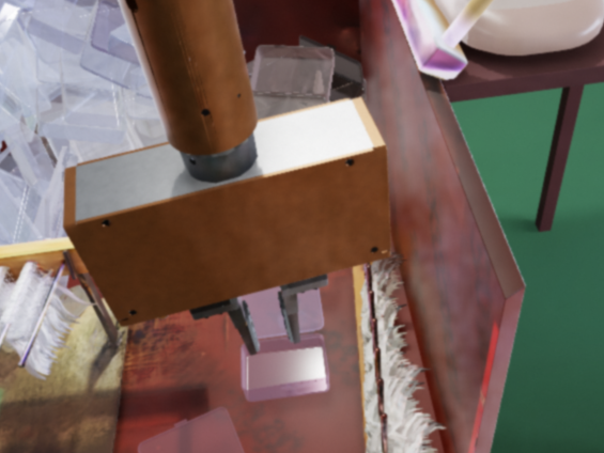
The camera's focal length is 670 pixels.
### Taking the spot at pixel <65, 185> as the closer one, how much farther is the rack located at <439, 55>, in centimeters? Digits only.
15.0

### Taking the spot at pixel <393, 405> as the closer one, how much farther is the spot at pixel <2, 361>, in centimeters? Digits only.
18.2

### Taking the loose empty clear box located at <56, 118> as the closer one, how much farther is the spot at pixel <556, 159>, in centimeters? Digits only.
103.2

### Taking the spot at pixel <339, 247> as the closer one, how much farther is the spot at pixel <368, 354>, in centimeters? Digits only.
21.7

### Between the rack located at <439, 55> and the loose empty clear box located at <56, 118>, what's the distance, in centimeters? Digits only.
41.5

### Is the gap between the camera and the spot at pixel <323, 197> smaller than 10 cm? (yes/no)
No.

### Taking depth into account, what's the distance between the spot at pixel <339, 247> and the spot at pixel <2, 361>, in centimeters? Digits only.
51.5

### What distance separates the spot at pixel <556, 159> from the spot at pixel <323, 197>, in centimeters? Digits only.
154.8

